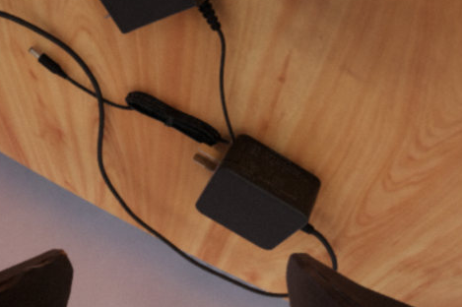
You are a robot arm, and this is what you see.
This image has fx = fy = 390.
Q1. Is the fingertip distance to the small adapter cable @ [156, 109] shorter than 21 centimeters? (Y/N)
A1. Y.

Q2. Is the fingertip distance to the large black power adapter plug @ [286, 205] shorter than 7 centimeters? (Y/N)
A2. N.

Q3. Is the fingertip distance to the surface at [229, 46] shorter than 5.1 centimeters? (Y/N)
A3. N.

